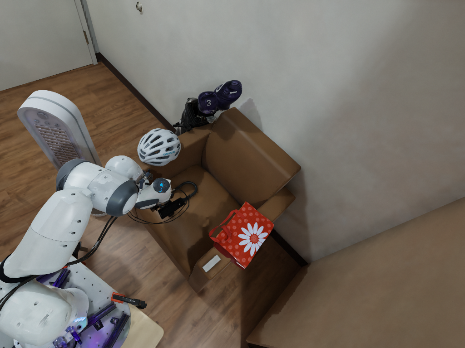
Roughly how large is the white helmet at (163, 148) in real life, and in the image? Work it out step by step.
Actual size: about 21.6 cm
Edge pixels: (139, 142), (179, 152)
Size in pixels = sqrt((179 - 139)^2 + (152 - 142)^2) = 41 px
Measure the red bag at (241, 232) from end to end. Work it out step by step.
Actual size: about 29.0 cm
Edge pixels: (223, 255), (258, 211)
Size in pixels = sqrt((258 - 223)^2 + (255 - 211)^2) = 56 px
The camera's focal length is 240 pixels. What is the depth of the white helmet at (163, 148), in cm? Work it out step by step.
Depth = focal length * actual size / size in pixels = 240 * 21.6 / 41 = 126.4 cm
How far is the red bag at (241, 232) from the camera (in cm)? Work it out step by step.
Depth = focal length * actual size / size in pixels = 240 * 29.0 / 56 = 124.3 cm
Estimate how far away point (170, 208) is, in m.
1.18
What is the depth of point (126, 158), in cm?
75.0
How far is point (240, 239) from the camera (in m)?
1.20
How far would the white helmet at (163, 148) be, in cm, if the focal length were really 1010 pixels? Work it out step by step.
Depth = focal length * actual size / size in pixels = 1010 * 21.6 / 41 = 532.1 cm
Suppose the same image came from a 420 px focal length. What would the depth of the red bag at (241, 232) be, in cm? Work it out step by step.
Depth = focal length * actual size / size in pixels = 420 * 29.0 / 56 = 217.5 cm
